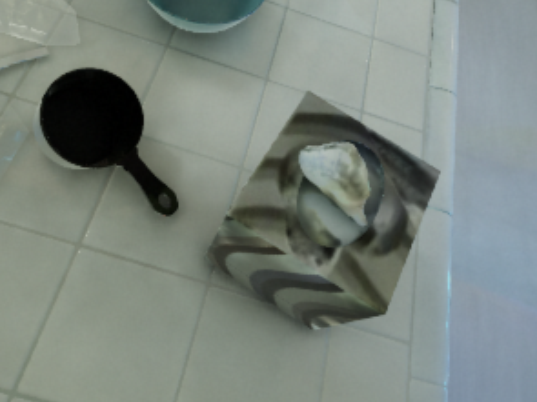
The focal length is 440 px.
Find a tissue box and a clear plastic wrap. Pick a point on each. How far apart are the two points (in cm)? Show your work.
Tissue box: pixel (292, 261), depth ~ 26.9 cm
Clear plastic wrap: pixel (11, 8), depth ~ 44.2 cm
Gap across the image ~ 33.9 cm
Depth gap = 44.2 - 26.9 = 17.3 cm
Distance = sqrt(gap across the image**2 + depth gap**2) = sqrt(33.9**2 + 17.3**2) = 38.1 cm
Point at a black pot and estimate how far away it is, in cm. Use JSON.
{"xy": [79, 102], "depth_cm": 38.8}
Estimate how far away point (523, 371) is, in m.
1.339
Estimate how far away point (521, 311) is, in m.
1.425
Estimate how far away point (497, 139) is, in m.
1.726
